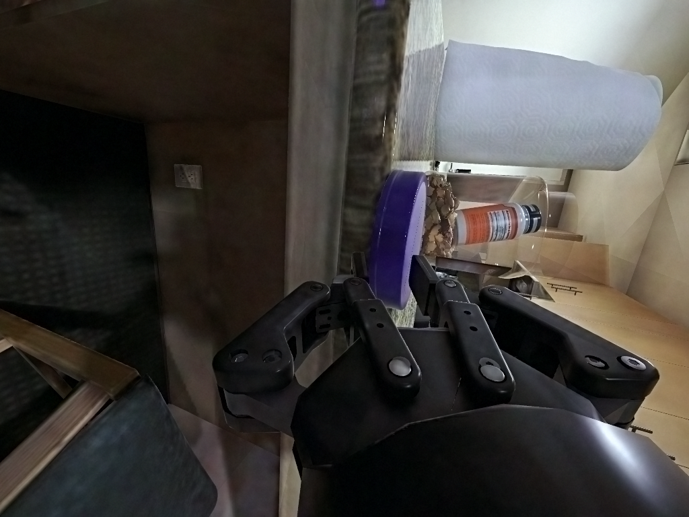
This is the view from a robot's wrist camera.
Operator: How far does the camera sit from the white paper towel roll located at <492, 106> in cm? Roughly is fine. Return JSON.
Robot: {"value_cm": 40}
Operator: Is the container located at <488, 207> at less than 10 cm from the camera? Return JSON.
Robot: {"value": false}
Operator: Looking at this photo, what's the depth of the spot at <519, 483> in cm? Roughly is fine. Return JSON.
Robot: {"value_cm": 3}
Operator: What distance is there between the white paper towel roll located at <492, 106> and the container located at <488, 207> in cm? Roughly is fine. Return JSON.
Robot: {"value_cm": 20}
